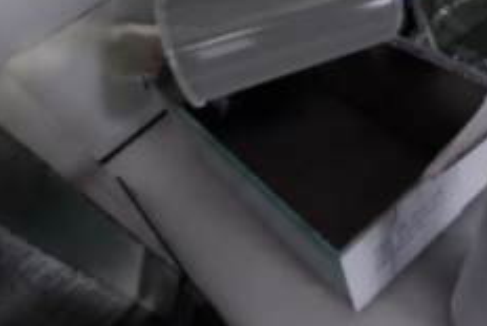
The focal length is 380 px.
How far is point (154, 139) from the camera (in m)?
0.546
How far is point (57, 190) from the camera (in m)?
0.231
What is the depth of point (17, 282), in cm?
21.8
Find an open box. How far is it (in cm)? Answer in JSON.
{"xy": [383, 146], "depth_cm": 44.1}
